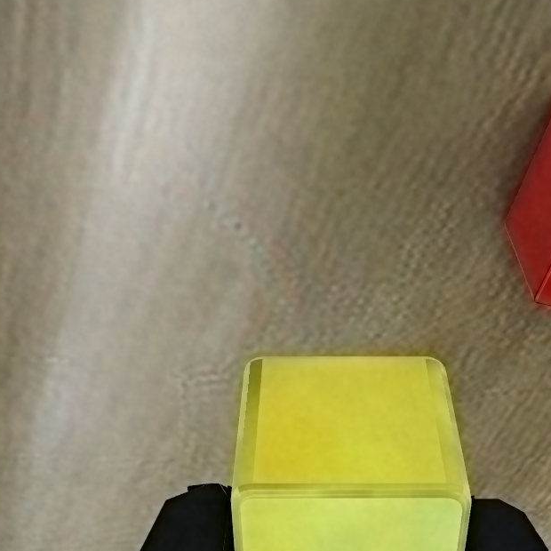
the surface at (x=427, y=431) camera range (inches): 4.4
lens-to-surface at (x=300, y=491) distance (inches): 4.1
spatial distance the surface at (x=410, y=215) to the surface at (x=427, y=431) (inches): 3.3
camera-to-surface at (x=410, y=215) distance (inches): 7.5
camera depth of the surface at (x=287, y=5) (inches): 6.6
